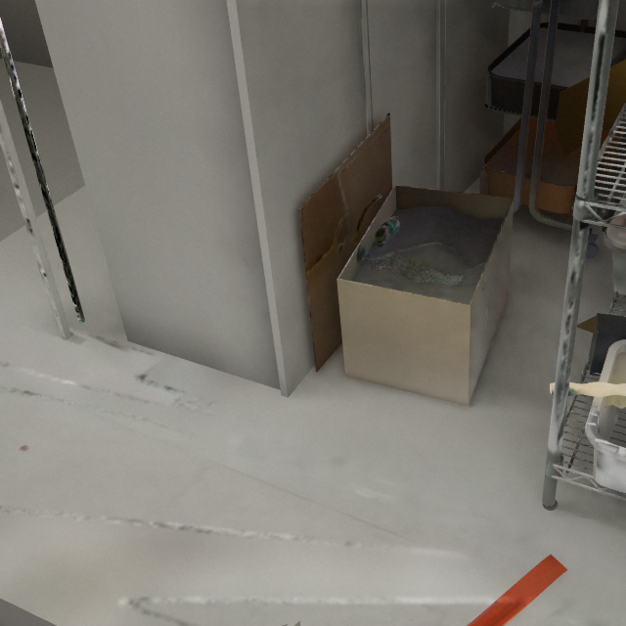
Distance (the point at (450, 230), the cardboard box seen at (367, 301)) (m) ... 0.35
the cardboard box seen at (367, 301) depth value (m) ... 1.98
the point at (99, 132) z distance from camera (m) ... 1.92
